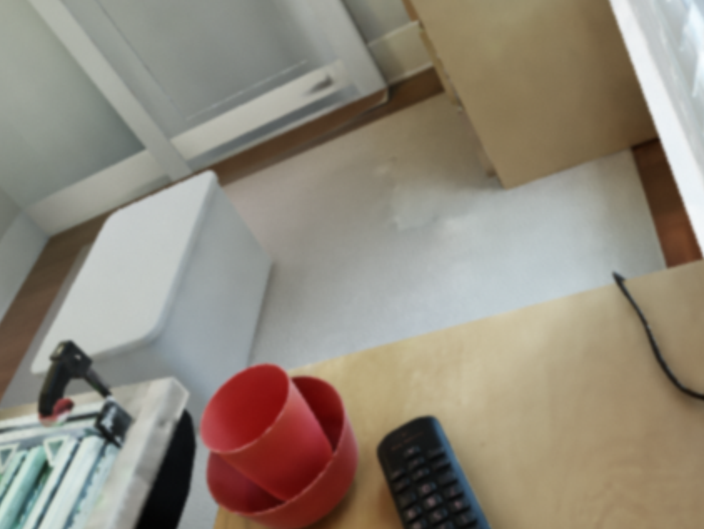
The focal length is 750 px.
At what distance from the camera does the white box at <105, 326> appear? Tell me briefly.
Roughly 1.77 m.
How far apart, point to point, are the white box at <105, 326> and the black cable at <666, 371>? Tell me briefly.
1.51 m
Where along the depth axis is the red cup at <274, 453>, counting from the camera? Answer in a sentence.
The camera is 0.50 m from the red cup at <274, 453>.
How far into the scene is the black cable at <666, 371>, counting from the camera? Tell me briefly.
About 0.49 m.
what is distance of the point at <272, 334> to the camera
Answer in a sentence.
The depth is 2.04 m.
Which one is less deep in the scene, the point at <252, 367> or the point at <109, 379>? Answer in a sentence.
The point at <252, 367> is closer to the camera.
